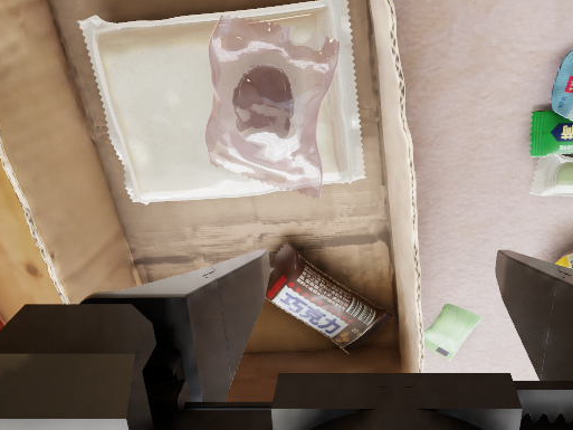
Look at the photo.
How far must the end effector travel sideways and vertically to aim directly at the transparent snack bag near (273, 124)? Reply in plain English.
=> Getting the TCP in line with the transparent snack bag near (273, 124) takes 4.7 centimetres left and 3.7 centimetres up.
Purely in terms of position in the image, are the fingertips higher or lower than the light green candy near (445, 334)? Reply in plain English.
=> In the image, the fingertips appear higher than the light green candy near (445, 334).
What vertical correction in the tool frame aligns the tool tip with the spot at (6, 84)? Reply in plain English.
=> In gripper coordinates, the vertical delta from the gripper's pointing axis to the spot at (6, 84) is 5.2 centimetres up.
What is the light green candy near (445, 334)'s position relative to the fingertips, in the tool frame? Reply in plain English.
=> The hand-frame displacement from the fingertips to the light green candy near (445, 334) is 4.4 centimetres right, 12.1 centimetres down and 11.2 centimetres forward.
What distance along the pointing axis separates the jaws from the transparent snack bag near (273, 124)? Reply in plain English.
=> Counting only the direction the gripper points, the transparent snack bag near (273, 124) is ahead of the jaw tips by 5.2 centimetres.
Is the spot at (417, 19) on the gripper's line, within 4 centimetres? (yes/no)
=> no
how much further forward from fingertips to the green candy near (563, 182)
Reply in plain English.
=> Measured along the approach axis, the fingertips are short of the green candy near (563, 182) by 10.2 centimetres.
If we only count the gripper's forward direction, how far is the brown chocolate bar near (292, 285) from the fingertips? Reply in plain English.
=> The approach-axis offset between the TCP and the brown chocolate bar near (292, 285) is 9.4 centimetres.
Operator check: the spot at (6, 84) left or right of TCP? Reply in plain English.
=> The lateral correction needed for the spot at (6, 84) is to the left.
